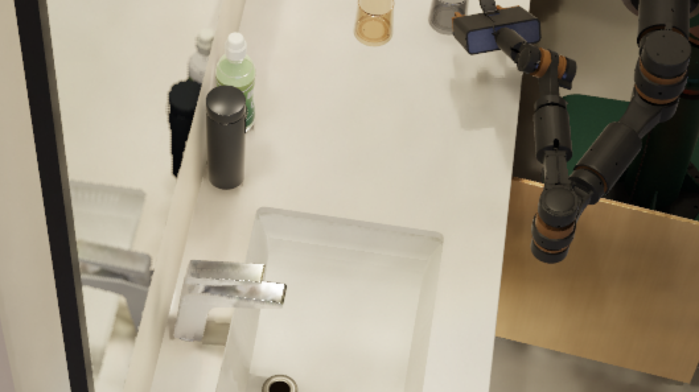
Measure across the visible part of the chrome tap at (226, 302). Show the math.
True span ≈ 16.8 cm
Opposite edges: (179, 299), (283, 306)
Span in the image = √((283 − 179)² + (306 − 299)²) = 104 px
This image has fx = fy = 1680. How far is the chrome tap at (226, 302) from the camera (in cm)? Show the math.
Depth = focal length × true span ÷ span in the image = 1680 × 16.8 ÷ 104 = 271.4 cm
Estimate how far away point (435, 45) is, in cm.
326.8
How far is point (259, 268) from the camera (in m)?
2.663
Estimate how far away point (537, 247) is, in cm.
284.3
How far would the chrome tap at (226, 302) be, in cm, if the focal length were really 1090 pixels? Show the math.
Depth = focal length × true span ÷ span in the image = 1090 × 16.8 ÷ 104 = 176.1 cm
